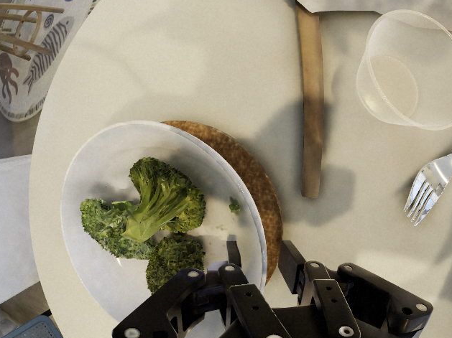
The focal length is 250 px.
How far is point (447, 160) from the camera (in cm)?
12.9
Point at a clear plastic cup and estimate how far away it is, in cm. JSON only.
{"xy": [396, 73], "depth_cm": 13.4}
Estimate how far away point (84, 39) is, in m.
0.216
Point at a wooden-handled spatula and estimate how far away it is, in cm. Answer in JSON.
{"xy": [310, 31], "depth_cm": 14.2}
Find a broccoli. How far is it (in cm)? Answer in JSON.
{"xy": [158, 207], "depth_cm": 16.3}
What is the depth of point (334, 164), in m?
0.170
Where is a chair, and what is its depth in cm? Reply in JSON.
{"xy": [34, 324], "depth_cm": 67.0}
